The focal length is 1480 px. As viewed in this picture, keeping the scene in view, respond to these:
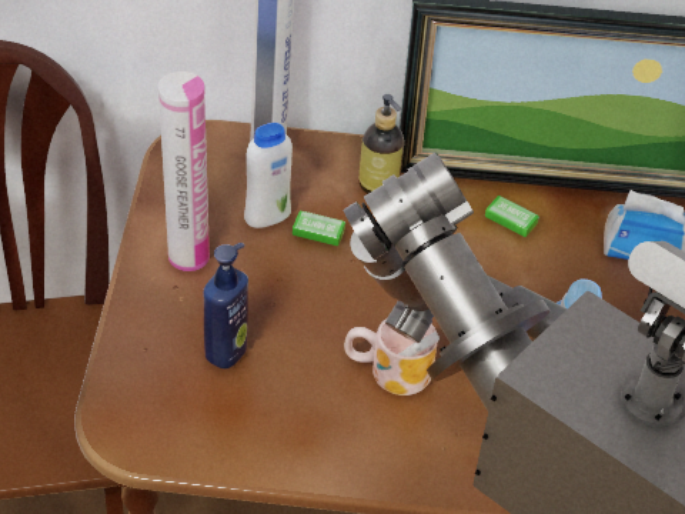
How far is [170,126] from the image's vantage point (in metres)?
2.300

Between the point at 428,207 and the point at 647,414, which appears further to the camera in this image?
the point at 428,207

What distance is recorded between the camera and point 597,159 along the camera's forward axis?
2716 millimetres

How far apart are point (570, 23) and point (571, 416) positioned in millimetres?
1072

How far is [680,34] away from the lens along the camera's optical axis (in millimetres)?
2517

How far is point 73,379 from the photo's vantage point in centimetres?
279.5

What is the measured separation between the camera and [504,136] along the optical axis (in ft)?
8.850

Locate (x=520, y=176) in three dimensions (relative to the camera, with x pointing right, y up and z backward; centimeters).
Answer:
(32.5, 14.8, -271.8)

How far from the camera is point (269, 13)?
8.101ft

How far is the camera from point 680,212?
2559 mm

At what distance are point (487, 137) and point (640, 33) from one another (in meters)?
0.342

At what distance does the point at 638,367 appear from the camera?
166.8 centimetres

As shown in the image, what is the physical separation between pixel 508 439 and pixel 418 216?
11.73 inches

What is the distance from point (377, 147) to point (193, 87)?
1.461 feet

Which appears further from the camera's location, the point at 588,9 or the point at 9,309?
the point at 9,309

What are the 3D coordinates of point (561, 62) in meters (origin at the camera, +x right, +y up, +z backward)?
(0.383, 0.341, -2.595)

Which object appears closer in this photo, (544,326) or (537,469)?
(537,469)
